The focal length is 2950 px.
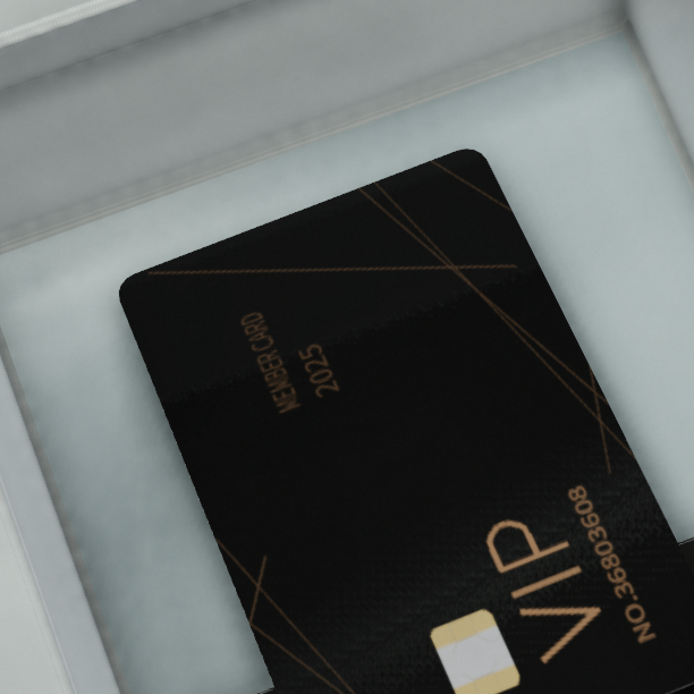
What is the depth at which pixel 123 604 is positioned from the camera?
0.392 meters

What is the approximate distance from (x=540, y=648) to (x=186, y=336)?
0.219ft

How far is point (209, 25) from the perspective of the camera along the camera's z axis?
0.390m

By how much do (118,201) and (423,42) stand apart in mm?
47

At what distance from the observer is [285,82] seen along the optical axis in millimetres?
402

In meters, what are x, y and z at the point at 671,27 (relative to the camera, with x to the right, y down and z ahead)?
(0.043, -0.042, 0.388)

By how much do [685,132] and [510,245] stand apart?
2.9 centimetres

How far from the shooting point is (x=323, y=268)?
40.0cm

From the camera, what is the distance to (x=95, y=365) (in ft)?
1.316

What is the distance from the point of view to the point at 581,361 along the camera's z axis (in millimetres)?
388

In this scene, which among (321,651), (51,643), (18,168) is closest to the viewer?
(51,643)

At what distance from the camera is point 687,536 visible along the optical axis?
39.2 cm

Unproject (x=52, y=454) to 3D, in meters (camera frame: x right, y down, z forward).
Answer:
(-0.040, 0.014, 0.398)

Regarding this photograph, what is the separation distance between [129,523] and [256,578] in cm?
2.6

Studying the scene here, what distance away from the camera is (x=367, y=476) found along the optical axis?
38.3 cm

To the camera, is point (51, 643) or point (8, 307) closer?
point (51, 643)

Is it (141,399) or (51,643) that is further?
(141,399)

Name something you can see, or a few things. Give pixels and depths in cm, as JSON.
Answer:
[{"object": "black card", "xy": [445, 411], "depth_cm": 38.7}]
